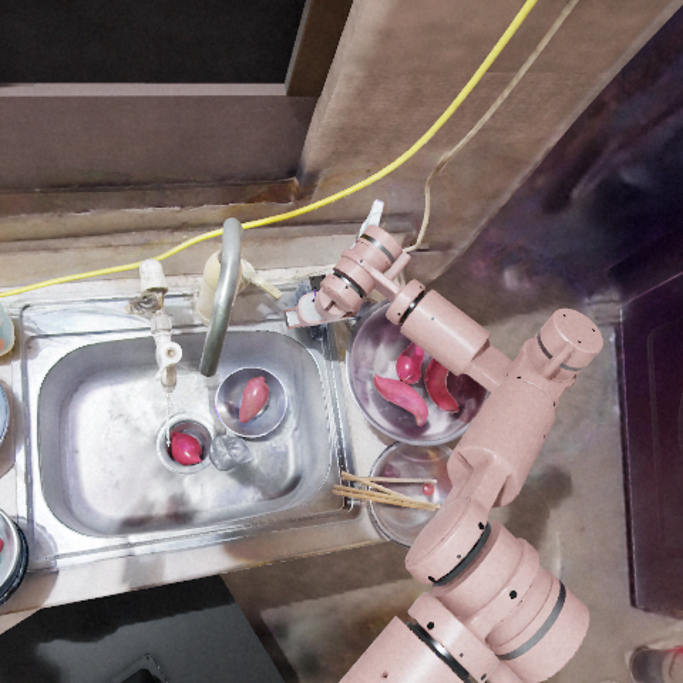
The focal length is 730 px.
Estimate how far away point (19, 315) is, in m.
1.142
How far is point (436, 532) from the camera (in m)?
0.604
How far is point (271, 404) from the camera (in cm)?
137.3
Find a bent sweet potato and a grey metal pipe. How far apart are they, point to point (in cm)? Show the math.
Bent sweet potato: pixel (437, 393), depth: about 122.1 cm
Grey metal pipe: pixel (229, 271), depth: about 82.0 cm
Gap in the image plane: about 31.3 cm
Depth gap = 122.1 - 82.0 = 40.1 cm
Distance = sqrt(gap in the image plane^2 + depth gap^2) = sqrt(31.3^2 + 40.1^2) = 50.9 cm
